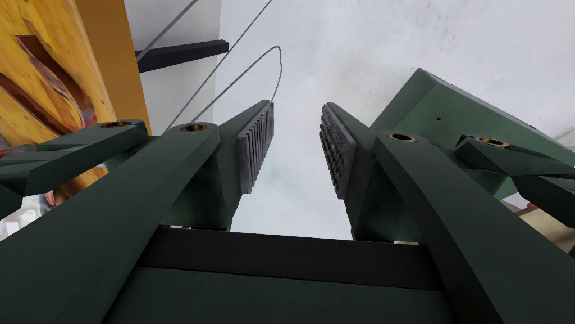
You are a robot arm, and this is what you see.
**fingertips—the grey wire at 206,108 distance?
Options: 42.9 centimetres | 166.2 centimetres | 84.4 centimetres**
42.9 centimetres

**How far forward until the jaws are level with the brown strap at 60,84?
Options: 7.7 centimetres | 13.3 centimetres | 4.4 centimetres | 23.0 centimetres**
7.7 centimetres

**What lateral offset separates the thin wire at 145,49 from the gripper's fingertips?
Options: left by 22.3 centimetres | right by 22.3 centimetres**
left by 22.3 centimetres

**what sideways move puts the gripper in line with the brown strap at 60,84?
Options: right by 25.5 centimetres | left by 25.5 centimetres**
left by 25.5 centimetres

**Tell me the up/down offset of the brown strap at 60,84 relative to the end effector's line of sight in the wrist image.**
up by 1.5 centimetres

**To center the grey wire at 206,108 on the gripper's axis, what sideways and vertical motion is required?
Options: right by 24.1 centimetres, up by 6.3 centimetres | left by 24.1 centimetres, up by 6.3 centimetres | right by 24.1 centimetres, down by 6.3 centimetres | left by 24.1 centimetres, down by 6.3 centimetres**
left by 24.1 centimetres, down by 6.3 centimetres

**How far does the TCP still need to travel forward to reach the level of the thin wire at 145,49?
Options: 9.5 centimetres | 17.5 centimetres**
17.5 centimetres

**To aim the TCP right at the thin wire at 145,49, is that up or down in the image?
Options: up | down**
up

